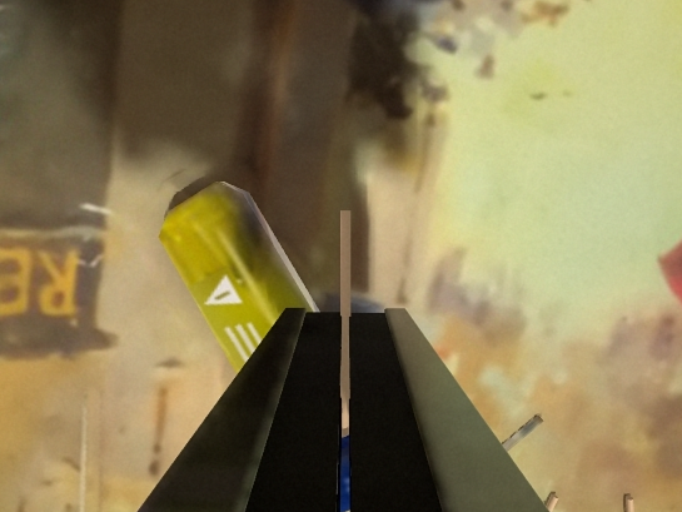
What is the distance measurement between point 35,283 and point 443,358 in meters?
0.12

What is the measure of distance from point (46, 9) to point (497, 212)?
5.09 inches

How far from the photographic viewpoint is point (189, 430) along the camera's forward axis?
14.0 cm

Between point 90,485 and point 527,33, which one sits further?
point 90,485

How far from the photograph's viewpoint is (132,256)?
13.2 cm

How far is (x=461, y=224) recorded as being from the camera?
129 mm

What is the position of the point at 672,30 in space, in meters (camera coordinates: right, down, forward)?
(0.086, -0.058, 0.121)

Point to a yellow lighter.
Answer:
(239, 272)

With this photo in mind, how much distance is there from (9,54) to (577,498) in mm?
201

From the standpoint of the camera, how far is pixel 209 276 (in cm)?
12.5

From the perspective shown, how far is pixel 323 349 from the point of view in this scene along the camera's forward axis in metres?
0.08

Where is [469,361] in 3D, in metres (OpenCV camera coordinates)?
(0.037, 0.030, 0.135)

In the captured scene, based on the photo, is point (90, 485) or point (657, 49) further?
point (90, 485)

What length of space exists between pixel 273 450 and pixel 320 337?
35 millimetres

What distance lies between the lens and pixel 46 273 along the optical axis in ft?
0.44

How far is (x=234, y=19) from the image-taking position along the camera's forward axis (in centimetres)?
12.2

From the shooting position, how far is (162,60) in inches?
4.89
